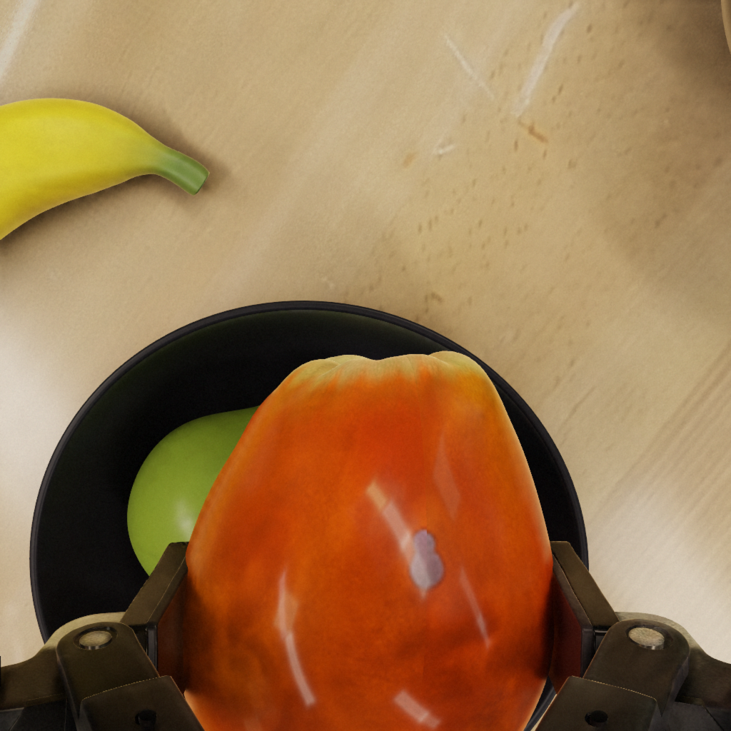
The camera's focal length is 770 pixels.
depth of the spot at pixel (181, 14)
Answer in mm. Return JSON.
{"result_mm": 266}
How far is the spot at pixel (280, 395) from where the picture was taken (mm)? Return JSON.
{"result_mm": 147}
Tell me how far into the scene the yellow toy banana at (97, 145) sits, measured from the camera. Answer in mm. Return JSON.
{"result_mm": 249}
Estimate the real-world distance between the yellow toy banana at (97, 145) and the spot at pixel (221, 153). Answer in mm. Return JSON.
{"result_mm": 44}
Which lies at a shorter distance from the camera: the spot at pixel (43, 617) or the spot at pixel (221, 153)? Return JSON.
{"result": "spot at pixel (43, 617)"}
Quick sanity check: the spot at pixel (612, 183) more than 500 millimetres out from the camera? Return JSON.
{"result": false}
